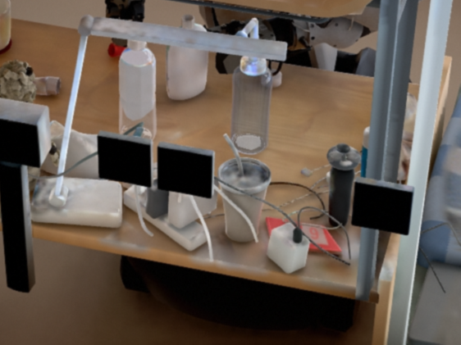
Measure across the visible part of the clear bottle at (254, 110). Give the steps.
True size ≈ 6.5 cm
Endpoints: (231, 109), (269, 111)
Size in the image = √((269 - 231)² + (111 - 109)²) = 38 px
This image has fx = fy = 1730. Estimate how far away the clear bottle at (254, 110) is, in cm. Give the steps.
Depth = focal length · true size / size in the image = 1730 · 6.5 / 38 = 295.9 cm
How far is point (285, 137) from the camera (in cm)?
298.3
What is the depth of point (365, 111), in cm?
304.3
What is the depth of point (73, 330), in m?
3.693
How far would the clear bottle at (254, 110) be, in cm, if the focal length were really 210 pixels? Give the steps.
Depth = focal length · true size / size in the image = 210 · 6.5 / 38 = 35.9 cm
